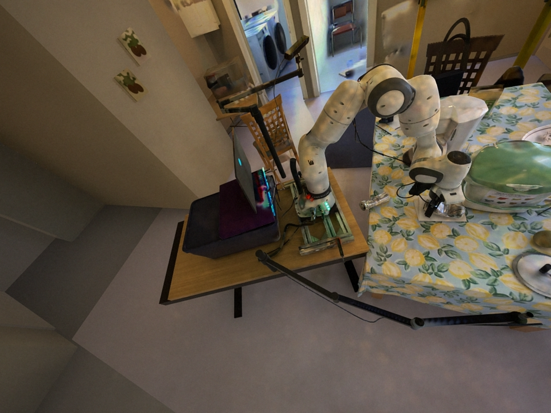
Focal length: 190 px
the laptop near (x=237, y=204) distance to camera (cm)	102.5
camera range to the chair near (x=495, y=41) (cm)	131.5
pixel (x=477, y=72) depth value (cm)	145.2
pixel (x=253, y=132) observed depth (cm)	193.7
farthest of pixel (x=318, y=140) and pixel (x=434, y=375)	pixel (x=434, y=375)
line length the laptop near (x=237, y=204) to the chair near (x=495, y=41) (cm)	205.7
